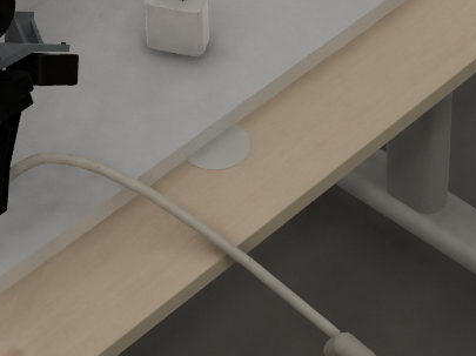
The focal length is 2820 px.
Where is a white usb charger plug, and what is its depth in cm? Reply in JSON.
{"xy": [171, 25], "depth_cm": 223.9}
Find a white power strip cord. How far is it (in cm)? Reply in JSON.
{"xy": [346, 342], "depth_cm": 210.7}
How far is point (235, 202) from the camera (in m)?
2.157
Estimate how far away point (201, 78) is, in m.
2.239
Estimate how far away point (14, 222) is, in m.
2.117
